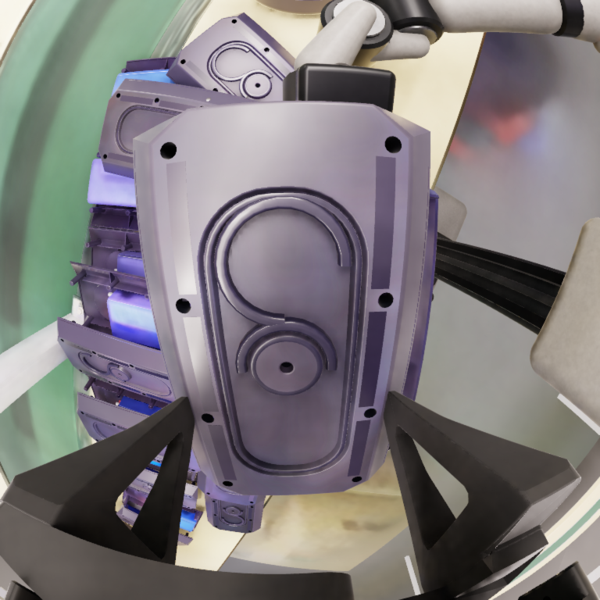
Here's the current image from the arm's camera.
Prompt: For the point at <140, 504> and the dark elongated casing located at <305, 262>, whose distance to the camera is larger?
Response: the point at <140, 504>

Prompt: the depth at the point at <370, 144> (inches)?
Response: 3.0 inches

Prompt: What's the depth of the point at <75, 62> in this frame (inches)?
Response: 9.1 inches

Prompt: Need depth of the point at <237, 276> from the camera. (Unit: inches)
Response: 3.7 inches

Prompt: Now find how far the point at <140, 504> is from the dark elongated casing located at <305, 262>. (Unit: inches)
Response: 26.2 inches

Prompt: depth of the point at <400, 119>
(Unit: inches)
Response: 3.0 inches

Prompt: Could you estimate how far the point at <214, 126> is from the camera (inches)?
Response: 2.8 inches

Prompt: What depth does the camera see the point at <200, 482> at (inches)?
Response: 14.2 inches

